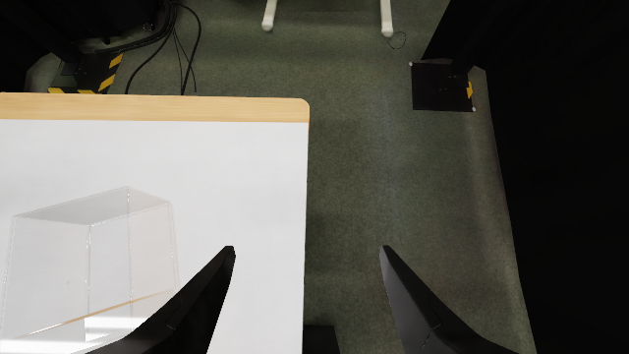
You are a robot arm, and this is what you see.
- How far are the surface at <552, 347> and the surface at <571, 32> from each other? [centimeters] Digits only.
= 114.8
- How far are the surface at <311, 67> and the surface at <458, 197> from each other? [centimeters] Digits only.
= 109.2
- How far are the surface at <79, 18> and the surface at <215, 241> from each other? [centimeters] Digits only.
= 175.5
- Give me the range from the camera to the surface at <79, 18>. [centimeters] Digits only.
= 128.5
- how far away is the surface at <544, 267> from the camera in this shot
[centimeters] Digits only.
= 86.7
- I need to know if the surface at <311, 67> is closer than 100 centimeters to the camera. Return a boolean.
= False
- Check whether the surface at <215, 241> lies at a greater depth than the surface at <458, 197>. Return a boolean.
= False
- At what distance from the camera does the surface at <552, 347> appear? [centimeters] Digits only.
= 82.9
